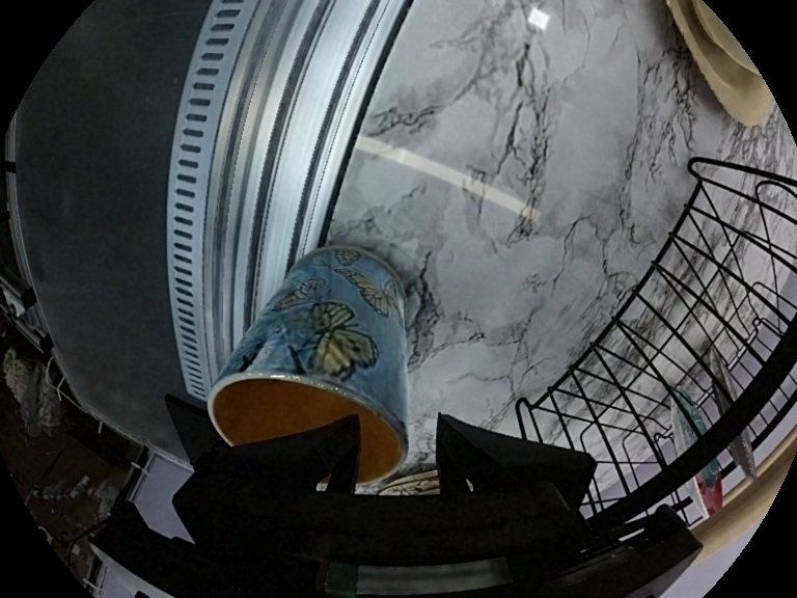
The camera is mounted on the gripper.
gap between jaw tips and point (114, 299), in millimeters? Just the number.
320
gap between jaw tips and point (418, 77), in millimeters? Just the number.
179
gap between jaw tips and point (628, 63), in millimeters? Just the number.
265
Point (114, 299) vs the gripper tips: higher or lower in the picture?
higher
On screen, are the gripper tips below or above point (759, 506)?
above
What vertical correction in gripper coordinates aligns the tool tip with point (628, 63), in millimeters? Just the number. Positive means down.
-214
